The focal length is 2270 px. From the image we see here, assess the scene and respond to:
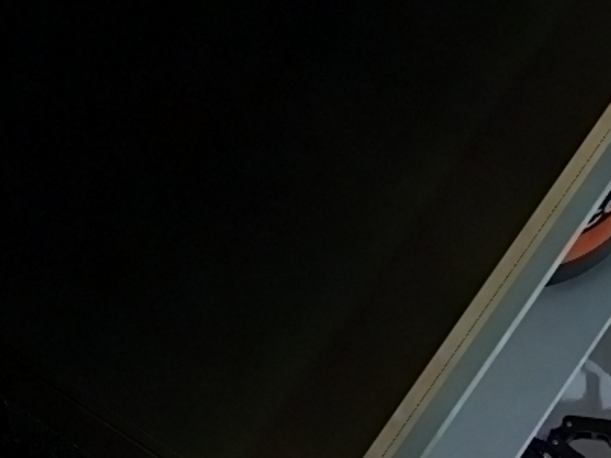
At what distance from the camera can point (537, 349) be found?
1.720 meters

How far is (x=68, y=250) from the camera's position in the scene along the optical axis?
1.032 meters

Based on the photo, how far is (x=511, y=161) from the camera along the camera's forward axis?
3.374 feet

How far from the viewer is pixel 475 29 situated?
105.4 centimetres

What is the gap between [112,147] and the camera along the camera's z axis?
3.439 feet

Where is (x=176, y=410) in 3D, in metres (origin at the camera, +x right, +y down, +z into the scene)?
(-0.056, 0.079, 1.001)

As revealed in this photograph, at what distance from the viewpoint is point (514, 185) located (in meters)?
1.024

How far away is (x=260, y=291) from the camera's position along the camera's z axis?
1017mm

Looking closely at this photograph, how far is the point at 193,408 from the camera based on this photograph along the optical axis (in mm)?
1000

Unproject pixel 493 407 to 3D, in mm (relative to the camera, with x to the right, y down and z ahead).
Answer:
(142, 135, 1707)

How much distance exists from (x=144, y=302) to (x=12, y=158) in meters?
0.095

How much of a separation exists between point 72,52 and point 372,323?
19.5 cm

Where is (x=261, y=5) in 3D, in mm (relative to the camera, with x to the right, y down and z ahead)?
(-20, -104, 1068)

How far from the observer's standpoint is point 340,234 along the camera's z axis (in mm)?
1023
